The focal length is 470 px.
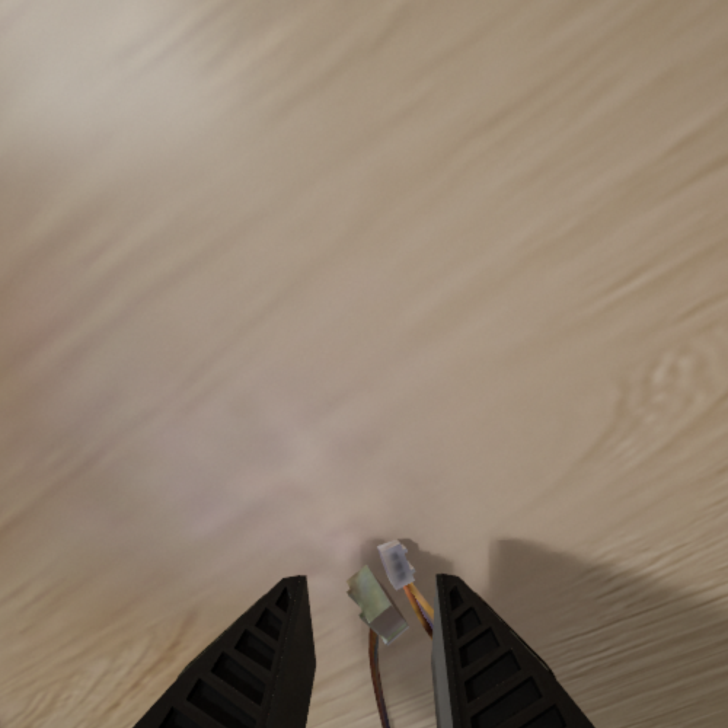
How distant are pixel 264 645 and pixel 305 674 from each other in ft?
0.06

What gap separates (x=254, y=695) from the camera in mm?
70

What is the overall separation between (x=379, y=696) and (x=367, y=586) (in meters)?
0.07

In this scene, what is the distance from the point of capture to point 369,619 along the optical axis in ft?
0.29

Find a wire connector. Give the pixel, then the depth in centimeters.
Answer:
(374, 596), 9.1 centimeters

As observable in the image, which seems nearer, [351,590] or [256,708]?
[256,708]

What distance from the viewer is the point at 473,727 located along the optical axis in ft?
0.21

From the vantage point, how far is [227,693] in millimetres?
69

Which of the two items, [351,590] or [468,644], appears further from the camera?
[351,590]

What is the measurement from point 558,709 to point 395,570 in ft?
0.15

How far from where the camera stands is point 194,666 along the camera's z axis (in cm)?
7.3

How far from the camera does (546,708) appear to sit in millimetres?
64

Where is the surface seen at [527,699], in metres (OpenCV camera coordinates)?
(0.025, 0.054, 0.067)

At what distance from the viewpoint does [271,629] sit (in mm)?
80

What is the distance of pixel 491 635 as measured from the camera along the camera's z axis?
7.6cm

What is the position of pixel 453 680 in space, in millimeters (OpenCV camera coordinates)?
(14, 52, 69)
